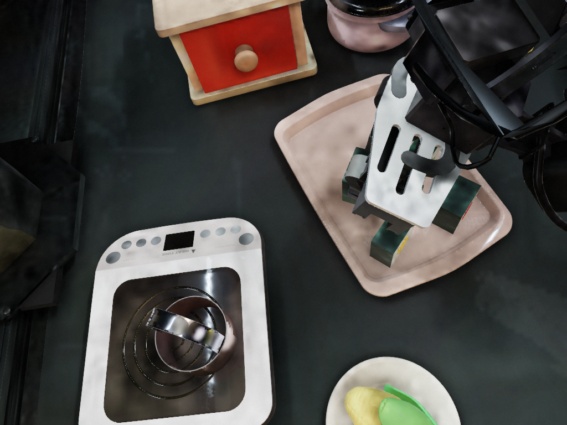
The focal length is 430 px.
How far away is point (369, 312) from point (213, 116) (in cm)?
27.8

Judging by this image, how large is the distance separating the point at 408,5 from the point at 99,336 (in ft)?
1.410

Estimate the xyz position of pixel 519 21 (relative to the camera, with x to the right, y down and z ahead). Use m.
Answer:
(0.111, -0.090, 0.204)

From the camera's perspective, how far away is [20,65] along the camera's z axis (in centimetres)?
58.5

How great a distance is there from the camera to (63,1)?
607mm

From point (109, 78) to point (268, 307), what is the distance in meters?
0.371

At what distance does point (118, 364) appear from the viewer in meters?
0.352

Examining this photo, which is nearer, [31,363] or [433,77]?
[433,77]

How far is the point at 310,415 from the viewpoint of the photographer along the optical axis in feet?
1.137

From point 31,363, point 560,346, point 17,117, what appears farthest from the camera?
point 17,117

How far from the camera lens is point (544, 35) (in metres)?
0.481

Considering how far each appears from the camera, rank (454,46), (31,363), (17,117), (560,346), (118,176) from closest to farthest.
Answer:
(454,46) → (560,346) → (31,363) → (118,176) → (17,117)

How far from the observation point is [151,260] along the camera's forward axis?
0.391 m

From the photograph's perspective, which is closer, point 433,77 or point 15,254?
point 433,77

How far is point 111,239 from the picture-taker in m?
0.444

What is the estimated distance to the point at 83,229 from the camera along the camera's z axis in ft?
1.488

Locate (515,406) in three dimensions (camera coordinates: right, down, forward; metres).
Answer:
(0.176, 0.147, 0.330)

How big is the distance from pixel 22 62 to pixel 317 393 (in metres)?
0.567

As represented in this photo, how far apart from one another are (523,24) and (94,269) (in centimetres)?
40.4

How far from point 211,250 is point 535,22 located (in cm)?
44.0

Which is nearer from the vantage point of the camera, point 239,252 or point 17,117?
point 239,252

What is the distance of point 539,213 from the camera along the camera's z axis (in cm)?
39.3

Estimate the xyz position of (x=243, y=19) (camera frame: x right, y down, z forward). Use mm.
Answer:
(-39, -187, 421)
